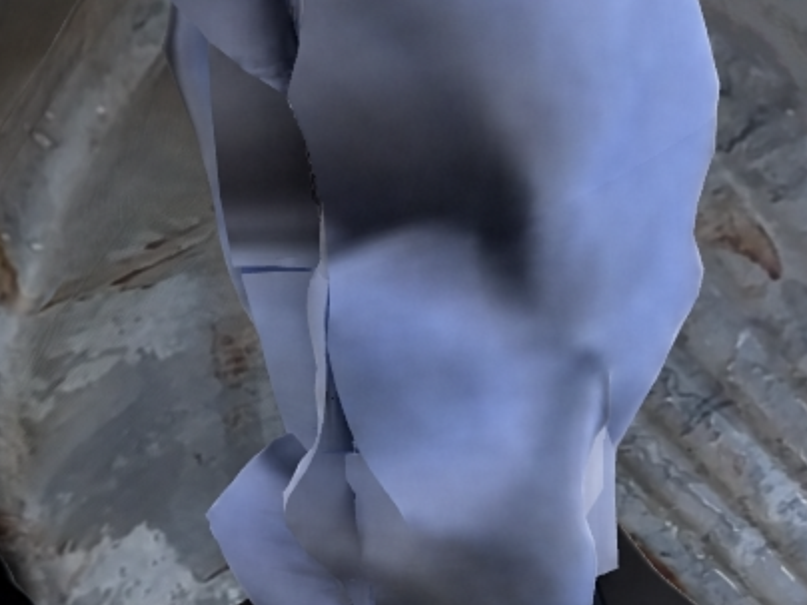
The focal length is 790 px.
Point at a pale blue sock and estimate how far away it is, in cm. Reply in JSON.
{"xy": [528, 94], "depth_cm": 4.4}
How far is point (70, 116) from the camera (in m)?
0.197
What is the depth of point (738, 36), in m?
0.238
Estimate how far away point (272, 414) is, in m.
0.390
